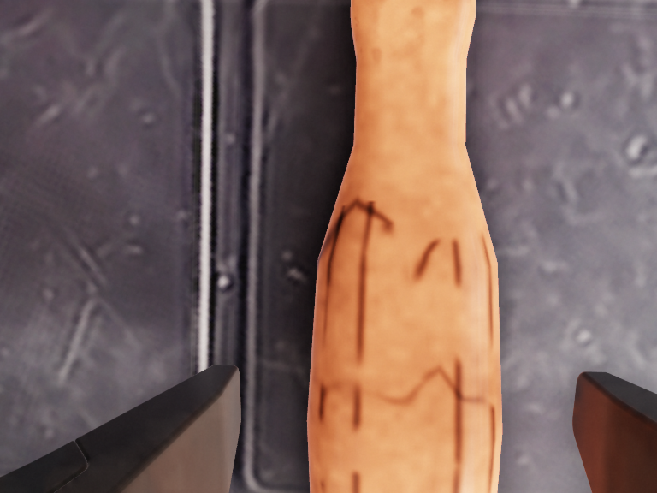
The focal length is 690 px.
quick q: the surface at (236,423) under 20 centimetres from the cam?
Yes.
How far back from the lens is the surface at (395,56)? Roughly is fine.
About 10 centimetres.
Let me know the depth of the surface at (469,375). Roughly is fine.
About 10 centimetres.
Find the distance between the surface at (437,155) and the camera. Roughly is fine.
About 10 centimetres.
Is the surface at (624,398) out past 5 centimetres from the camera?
Yes.
